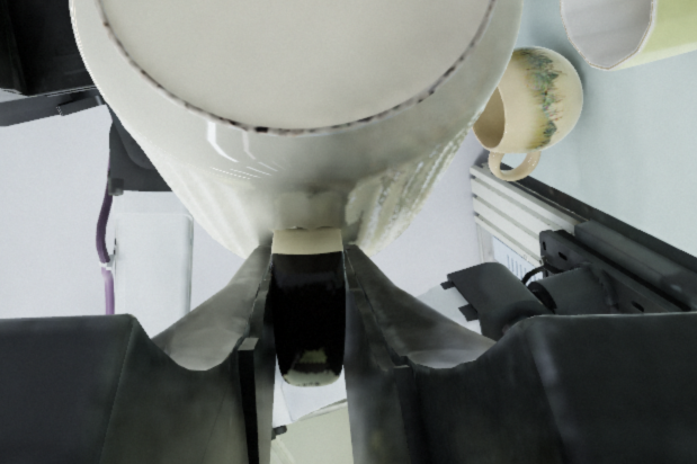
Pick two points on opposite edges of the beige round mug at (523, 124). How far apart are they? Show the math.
True span ≈ 13.3 cm
Opposite edges: (496, 176), (561, 55)
Apparent span = √((561 - 496)² + (176 - 55)²) = 137 px
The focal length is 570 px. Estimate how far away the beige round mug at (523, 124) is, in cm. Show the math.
Distance from the camera = focal length × true span / apparent span = 570 × 13.3 / 137 = 55.3 cm
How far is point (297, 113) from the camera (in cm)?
9.1
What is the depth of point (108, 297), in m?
0.434
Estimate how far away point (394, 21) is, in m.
0.097
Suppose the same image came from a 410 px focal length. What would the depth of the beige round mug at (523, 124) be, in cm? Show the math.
Distance from the camera = focal length × true span / apparent span = 410 × 13.3 / 137 = 39.8 cm
